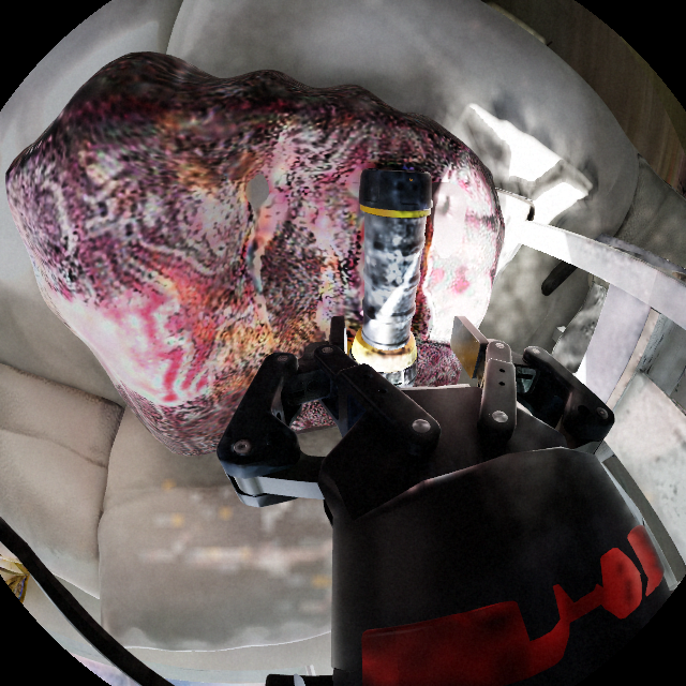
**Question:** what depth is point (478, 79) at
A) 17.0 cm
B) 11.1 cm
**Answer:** A)

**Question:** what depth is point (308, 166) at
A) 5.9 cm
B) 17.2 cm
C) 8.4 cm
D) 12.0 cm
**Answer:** B)

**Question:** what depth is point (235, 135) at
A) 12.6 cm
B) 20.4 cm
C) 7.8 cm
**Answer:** A)

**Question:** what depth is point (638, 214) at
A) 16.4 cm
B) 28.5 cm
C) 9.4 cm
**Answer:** B)

